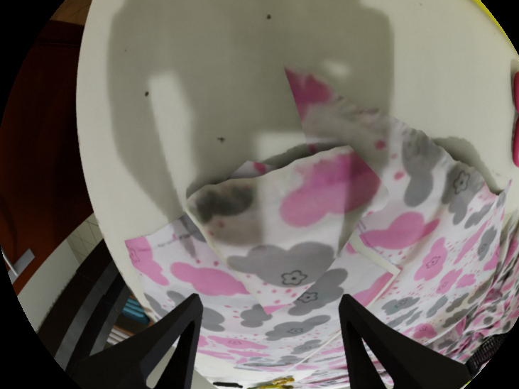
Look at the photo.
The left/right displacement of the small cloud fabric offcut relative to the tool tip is 1.2 centimetres to the right.
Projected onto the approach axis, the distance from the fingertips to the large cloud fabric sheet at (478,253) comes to 2.4 centimetres.
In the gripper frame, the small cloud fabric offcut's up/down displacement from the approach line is 4.1 centimetres up.
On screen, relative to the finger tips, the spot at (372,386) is lower.
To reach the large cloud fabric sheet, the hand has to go right.
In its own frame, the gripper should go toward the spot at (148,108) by 5.4 centimetres to the left and 10.1 centimetres up.
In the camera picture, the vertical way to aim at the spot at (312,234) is up.
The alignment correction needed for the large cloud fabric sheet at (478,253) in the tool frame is 24.0 centimetres to the right and 2.2 centimetres down.
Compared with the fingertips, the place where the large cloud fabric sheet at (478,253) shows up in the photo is higher.
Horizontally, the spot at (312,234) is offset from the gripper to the right.
